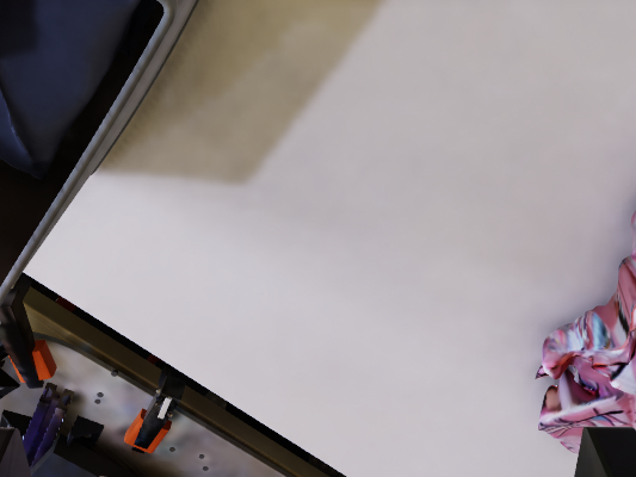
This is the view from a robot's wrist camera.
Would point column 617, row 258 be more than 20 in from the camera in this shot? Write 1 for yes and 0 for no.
0

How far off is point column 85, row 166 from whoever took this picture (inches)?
Maybe 10.1 in.

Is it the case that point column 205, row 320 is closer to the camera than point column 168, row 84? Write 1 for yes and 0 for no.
0

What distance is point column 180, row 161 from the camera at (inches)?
Roughly 15.7 in from the viewpoint.

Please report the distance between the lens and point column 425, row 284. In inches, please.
That's 17.1 in.

